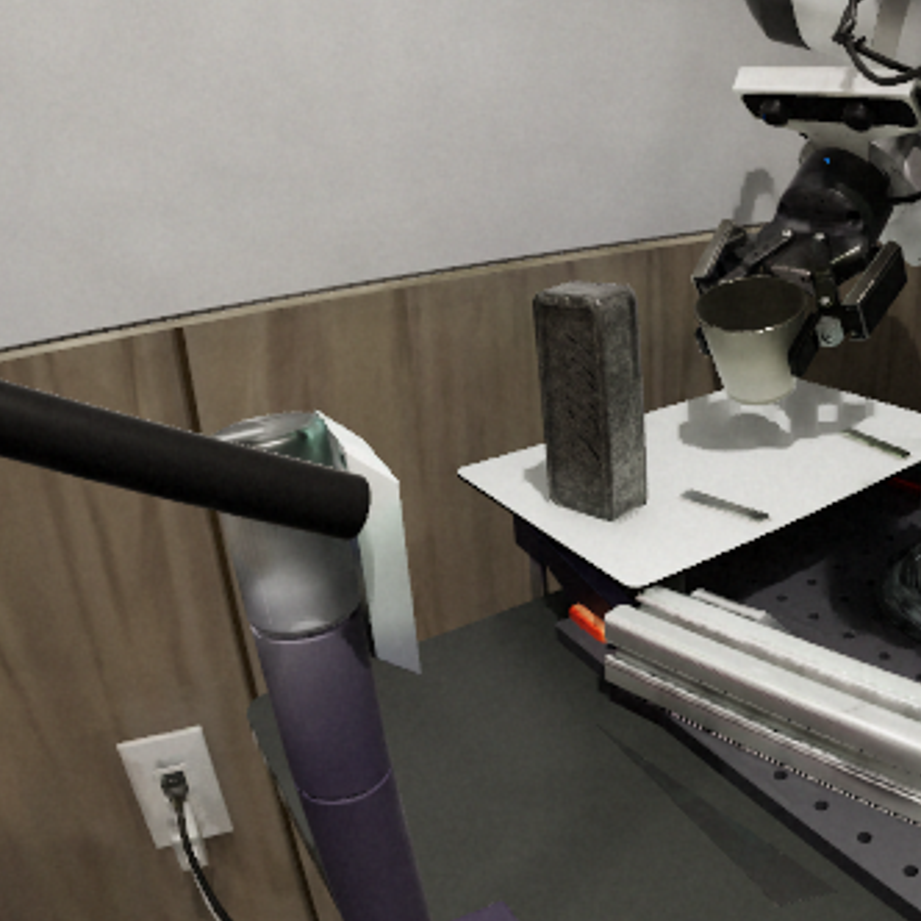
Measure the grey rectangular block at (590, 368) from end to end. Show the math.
True size: about 13.1 cm
Edges: (583, 283), (603, 521)
Apparent size = sqrt((603 - 583)^2 + (521 - 283)^2) = 239 px
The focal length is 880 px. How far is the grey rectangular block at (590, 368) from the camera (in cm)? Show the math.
Distance = focal length * true size / apparent size = 880 * 13.1 / 239 = 48.2 cm
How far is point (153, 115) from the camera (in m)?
0.617
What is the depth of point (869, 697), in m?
0.324
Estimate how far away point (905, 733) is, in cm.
28.8
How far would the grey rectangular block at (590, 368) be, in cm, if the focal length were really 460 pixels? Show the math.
Distance = focal length * true size / apparent size = 460 * 13.1 / 239 = 25.2 cm
